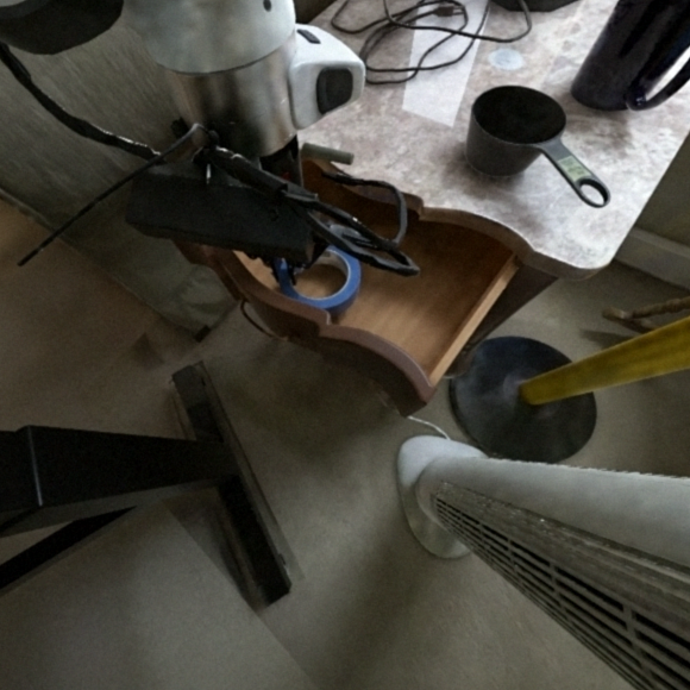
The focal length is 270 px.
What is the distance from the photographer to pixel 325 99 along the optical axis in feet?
0.66

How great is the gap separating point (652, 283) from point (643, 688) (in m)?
1.13

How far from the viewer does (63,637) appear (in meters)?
0.52

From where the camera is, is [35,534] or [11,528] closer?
[11,528]

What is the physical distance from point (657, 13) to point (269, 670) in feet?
3.79

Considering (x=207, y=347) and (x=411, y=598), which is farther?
(x=207, y=347)

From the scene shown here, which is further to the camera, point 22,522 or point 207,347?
point 207,347

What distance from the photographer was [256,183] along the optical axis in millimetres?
148

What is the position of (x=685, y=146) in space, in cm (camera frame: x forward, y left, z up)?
(74.3, -73.9, 42.9)

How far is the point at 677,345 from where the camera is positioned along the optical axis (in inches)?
16.23

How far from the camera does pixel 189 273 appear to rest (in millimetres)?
680

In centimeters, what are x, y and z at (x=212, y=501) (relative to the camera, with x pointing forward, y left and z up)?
(65.3, 38.1, -43.9)

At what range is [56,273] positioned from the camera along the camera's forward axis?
3.117 ft

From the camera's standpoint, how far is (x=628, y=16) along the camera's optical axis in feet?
1.04

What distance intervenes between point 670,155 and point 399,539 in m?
0.77

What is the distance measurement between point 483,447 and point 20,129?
982 mm

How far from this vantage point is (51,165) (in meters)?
0.28
